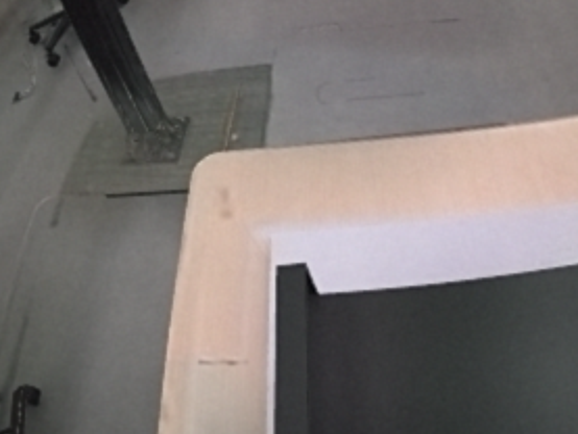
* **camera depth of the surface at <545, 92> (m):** 1.37
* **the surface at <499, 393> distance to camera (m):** 0.23
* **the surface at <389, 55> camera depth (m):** 1.56
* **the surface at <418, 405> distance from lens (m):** 0.23
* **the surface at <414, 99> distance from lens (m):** 1.44
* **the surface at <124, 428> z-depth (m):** 1.04
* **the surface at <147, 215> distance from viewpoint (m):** 1.36
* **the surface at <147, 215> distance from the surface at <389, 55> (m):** 0.88
